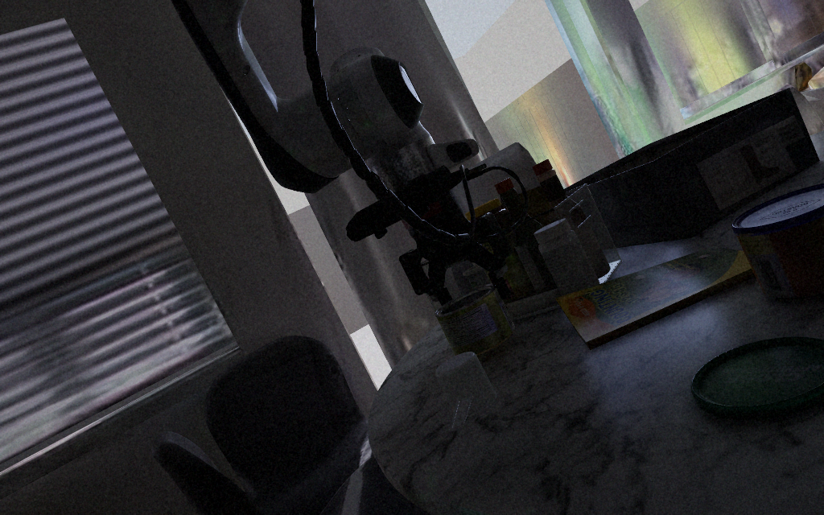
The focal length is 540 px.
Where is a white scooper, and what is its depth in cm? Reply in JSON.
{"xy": [470, 384], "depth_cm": 50.6}
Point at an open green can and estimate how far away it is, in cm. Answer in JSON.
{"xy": [488, 319], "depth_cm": 63.1}
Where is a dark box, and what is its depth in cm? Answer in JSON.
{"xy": [700, 158], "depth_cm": 73.8}
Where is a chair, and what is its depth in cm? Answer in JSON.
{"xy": [201, 490], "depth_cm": 73.4}
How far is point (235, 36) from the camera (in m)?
0.48
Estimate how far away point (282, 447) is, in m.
1.59
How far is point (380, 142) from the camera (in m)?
0.57
